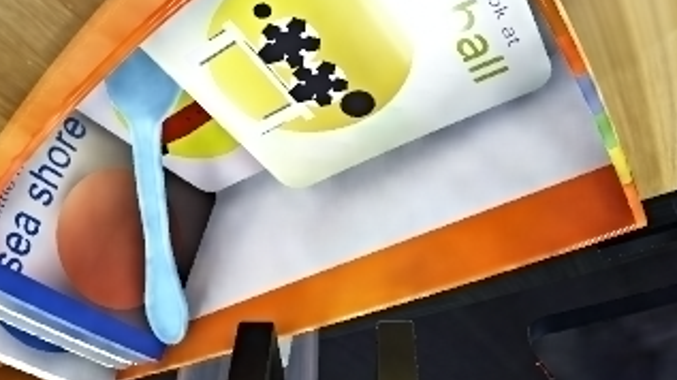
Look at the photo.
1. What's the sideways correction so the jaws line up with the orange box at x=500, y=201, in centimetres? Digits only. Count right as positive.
+4.7
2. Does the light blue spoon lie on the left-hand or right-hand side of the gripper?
left
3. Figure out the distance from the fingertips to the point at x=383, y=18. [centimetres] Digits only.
9.2
